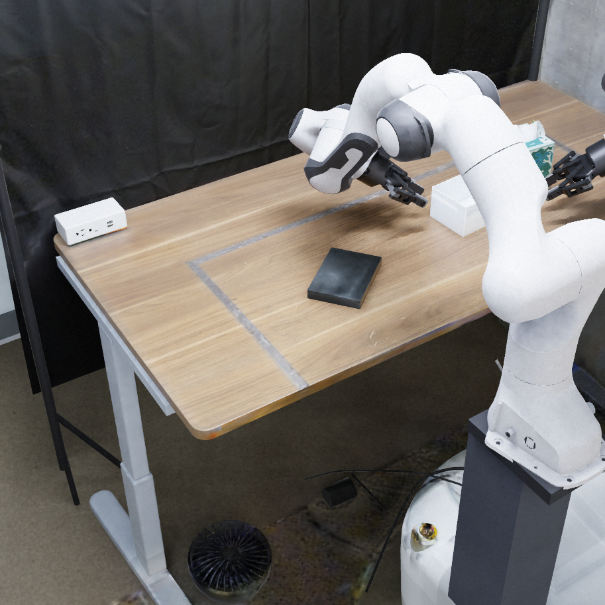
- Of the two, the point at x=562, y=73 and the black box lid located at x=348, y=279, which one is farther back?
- the point at x=562, y=73
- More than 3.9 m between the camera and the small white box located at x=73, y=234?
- no
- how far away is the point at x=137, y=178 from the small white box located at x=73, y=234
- 0.21 m
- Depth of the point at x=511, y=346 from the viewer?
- 1.58 m
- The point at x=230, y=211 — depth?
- 2.29 m
